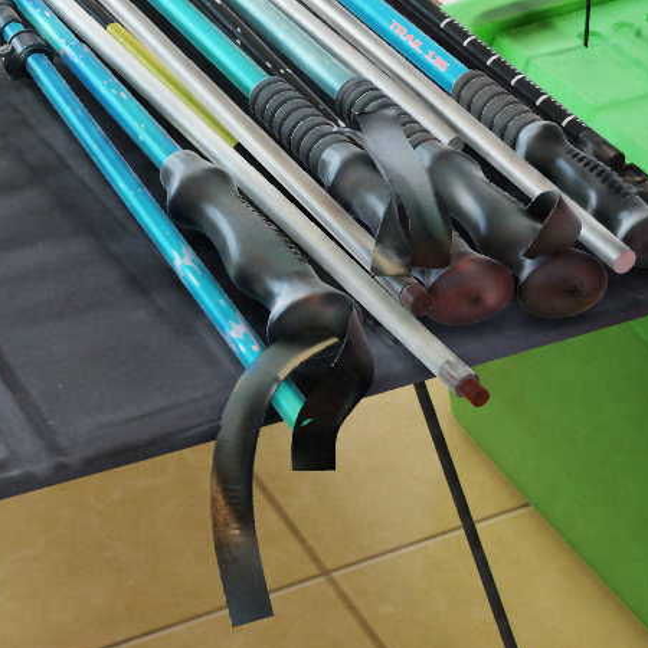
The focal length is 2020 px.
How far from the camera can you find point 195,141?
117.9 centimetres

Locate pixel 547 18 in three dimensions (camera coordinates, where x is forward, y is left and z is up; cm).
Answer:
(165.8, -18.3, 25.1)

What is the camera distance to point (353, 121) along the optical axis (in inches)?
44.28

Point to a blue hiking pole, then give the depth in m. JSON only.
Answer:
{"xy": [307, 323], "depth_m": 1.000}

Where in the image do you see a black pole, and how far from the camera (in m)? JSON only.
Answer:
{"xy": [480, 55], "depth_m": 1.262}

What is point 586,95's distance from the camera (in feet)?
5.099

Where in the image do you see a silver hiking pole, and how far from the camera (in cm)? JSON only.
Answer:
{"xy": [501, 159], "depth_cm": 113.6}

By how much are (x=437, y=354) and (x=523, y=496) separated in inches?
28.75

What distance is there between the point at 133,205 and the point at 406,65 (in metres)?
0.211

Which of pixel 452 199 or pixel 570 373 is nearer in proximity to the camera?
pixel 452 199

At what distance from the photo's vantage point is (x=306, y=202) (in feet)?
3.605

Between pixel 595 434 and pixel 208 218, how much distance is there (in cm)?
54.2

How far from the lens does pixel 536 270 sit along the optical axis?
102.9cm

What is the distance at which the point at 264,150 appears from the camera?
44.83 inches

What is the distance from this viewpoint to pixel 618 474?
1523 mm

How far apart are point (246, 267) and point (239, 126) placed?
0.485 ft

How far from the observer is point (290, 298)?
1005 millimetres

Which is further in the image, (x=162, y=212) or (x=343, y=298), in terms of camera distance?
(x=162, y=212)

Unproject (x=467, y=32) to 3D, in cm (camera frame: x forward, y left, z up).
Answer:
(128.0, -9.1, 18.4)

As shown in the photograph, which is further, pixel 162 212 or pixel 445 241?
pixel 162 212
